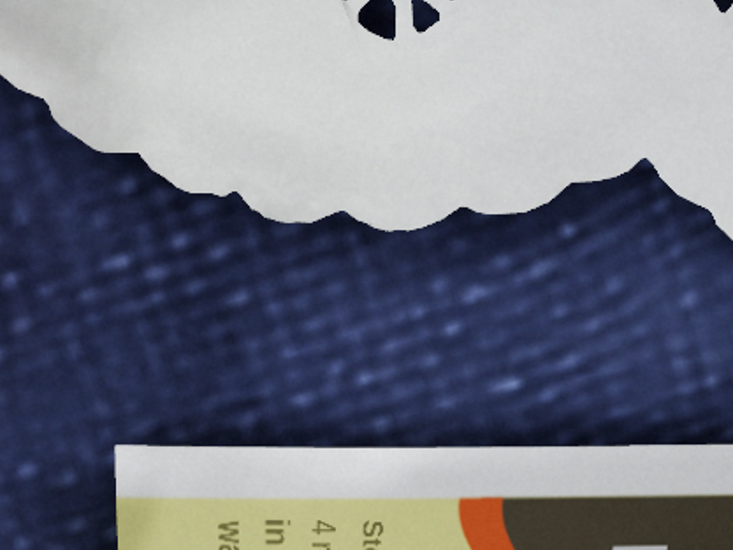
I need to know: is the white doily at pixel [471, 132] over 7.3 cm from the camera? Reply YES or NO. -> YES
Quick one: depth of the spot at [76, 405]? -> 17.2 cm
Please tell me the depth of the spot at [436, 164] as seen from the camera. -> 15.6 cm
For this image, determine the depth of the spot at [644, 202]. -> 17.3 cm
